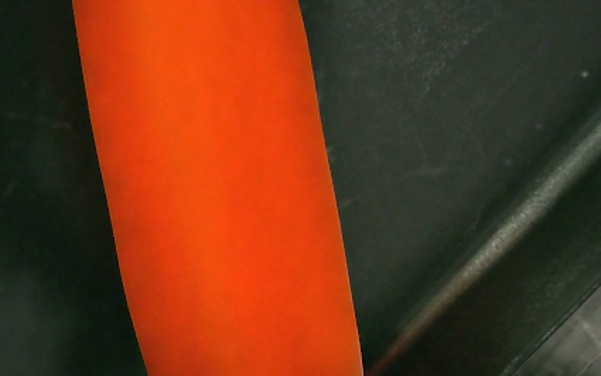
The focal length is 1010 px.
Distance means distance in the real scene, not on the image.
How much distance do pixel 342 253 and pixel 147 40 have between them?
0.051m

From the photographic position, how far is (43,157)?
7.00 inches

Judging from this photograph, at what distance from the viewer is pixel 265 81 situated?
0.466ft

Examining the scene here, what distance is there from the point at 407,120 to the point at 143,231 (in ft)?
0.233

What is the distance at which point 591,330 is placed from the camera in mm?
265

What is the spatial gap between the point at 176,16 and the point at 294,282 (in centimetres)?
4.4

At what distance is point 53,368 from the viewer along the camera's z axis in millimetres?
203

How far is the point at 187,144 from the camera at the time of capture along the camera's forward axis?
0.464ft

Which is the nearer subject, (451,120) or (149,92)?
(149,92)

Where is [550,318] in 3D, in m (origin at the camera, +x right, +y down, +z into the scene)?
(0.054, 0.028, 0.218)

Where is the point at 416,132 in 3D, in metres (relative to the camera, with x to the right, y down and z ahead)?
(0.024, -0.011, 0.205)

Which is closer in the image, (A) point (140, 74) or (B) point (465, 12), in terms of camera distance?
(A) point (140, 74)

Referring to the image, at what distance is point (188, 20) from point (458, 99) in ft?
0.275

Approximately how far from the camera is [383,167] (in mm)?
206

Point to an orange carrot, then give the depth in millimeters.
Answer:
(253, 184), 145 millimeters

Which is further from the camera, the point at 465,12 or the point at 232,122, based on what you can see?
the point at 465,12

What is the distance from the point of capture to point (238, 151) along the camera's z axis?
0.468 ft

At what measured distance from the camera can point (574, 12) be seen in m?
0.203
